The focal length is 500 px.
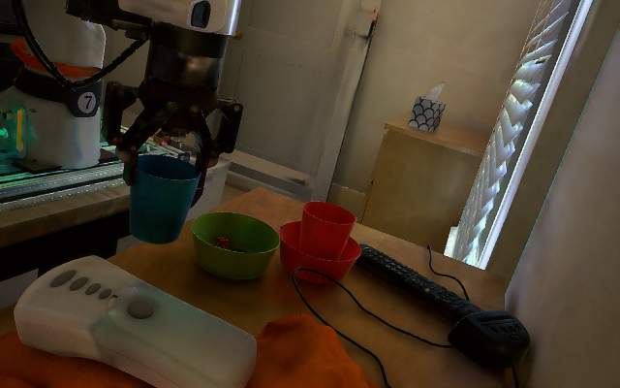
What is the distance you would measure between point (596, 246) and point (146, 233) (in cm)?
46.9

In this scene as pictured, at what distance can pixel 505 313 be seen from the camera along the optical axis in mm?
635

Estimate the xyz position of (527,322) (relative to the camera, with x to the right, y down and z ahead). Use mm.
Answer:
(294, 174, 678)

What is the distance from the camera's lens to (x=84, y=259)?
308mm

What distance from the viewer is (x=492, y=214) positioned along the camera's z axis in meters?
1.830

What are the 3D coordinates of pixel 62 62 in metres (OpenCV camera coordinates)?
(-0.373, -0.198, 0.754)

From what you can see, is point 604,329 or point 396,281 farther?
point 396,281

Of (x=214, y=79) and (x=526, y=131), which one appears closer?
(x=214, y=79)

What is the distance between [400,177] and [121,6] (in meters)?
1.797

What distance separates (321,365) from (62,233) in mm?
618

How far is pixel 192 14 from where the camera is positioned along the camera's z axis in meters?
0.427

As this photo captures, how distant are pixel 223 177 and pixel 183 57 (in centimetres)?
198.4

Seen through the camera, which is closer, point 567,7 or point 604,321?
point 604,321

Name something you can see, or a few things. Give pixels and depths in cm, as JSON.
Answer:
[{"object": "tissue box", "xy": [431, 110], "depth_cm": 214.1}, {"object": "green bowl", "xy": [245, 248], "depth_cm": 71.3}, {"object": "black remote", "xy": [427, 291], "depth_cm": 68.3}, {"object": "white remote", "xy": [85, 325], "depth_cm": 26.1}, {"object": "blue cup", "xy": [161, 180], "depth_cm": 52.0}]

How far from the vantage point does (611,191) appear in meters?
0.518

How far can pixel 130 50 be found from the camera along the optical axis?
650mm

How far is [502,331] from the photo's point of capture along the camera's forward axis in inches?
23.55

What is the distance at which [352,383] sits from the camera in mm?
306
